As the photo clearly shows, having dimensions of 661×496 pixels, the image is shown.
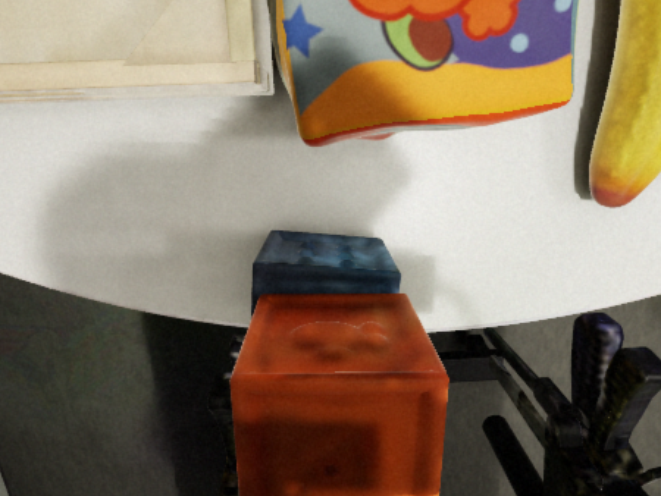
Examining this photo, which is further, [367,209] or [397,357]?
[367,209]

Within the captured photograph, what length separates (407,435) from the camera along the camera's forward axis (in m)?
0.11

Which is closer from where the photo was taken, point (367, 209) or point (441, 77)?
point (441, 77)

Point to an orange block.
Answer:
(372, 423)

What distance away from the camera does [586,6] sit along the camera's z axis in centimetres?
18.3

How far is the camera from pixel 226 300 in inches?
8.43

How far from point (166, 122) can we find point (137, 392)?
1061 millimetres

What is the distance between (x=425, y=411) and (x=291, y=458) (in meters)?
0.04

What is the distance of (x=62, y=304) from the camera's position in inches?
39.59

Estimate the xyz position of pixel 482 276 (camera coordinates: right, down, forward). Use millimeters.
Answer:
(74, 14, 213)

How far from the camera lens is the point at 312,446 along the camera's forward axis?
0.370 ft

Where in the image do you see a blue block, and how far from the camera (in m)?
(304, 269), 0.153 m

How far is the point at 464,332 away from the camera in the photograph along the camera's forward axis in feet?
3.42

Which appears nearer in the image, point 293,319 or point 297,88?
point 297,88

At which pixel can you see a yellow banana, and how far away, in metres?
[655,81], 0.161 metres

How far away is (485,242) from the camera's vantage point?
0.685ft

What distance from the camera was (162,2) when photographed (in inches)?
6.85

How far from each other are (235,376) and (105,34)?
0.16 meters

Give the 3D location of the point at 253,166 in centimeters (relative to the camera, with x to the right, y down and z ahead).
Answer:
(-3.6, -3.7, 19.7)

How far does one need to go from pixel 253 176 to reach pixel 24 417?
1.26 m
